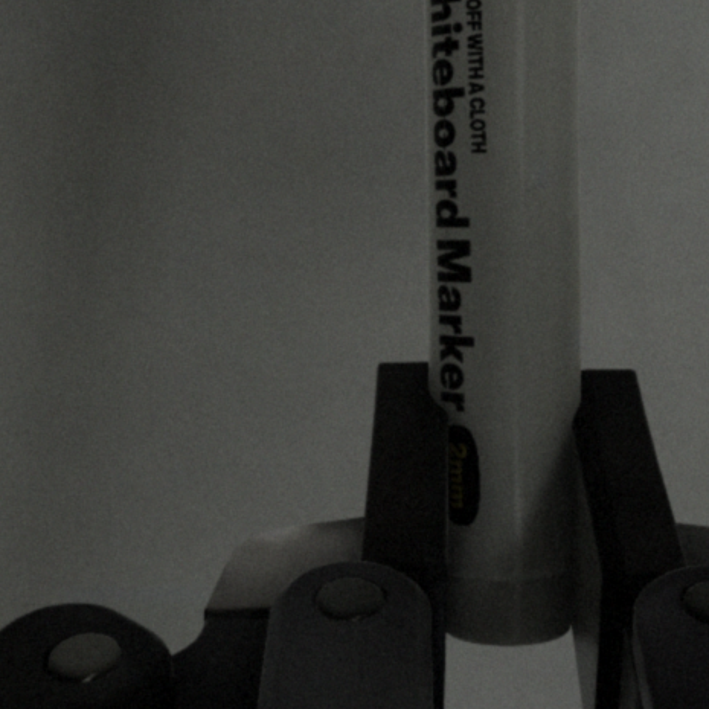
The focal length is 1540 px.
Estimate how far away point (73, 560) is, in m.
0.33
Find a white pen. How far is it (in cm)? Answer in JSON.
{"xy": [479, 339], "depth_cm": 14.2}
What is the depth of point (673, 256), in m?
0.30
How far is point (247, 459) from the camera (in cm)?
31.8
